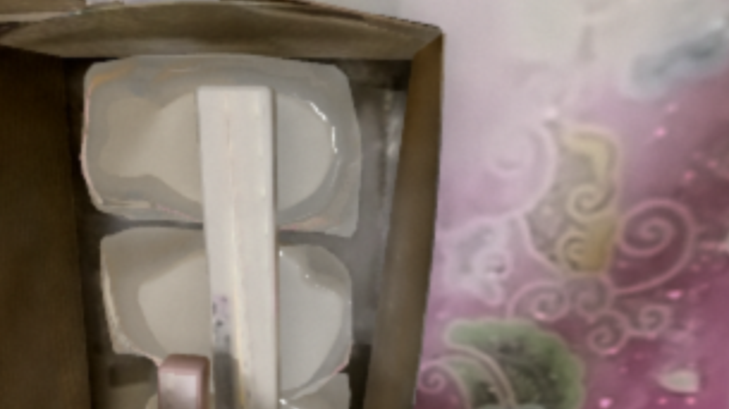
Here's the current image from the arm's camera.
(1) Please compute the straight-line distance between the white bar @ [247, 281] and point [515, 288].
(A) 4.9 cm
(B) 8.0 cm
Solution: B
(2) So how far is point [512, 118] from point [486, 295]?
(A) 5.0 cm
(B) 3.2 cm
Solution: A
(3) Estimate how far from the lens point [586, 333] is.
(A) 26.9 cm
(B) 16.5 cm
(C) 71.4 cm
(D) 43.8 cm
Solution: B
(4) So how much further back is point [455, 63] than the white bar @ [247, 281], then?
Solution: 2.1 cm.
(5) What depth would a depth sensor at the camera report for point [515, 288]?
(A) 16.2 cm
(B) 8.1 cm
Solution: A
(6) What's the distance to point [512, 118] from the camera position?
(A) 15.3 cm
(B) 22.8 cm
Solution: A
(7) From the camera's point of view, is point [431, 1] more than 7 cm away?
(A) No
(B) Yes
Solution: B
